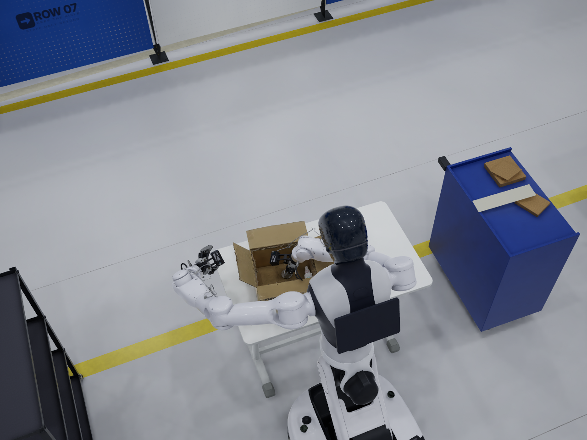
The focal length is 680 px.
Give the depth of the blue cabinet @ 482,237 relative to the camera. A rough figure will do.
358 cm

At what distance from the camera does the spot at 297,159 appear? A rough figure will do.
496 cm

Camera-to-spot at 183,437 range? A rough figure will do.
368 cm

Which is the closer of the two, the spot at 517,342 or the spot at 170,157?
the spot at 517,342

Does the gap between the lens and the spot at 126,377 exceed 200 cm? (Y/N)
Y

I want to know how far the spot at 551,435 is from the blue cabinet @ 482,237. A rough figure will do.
113 cm

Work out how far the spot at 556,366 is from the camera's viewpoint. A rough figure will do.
389 cm

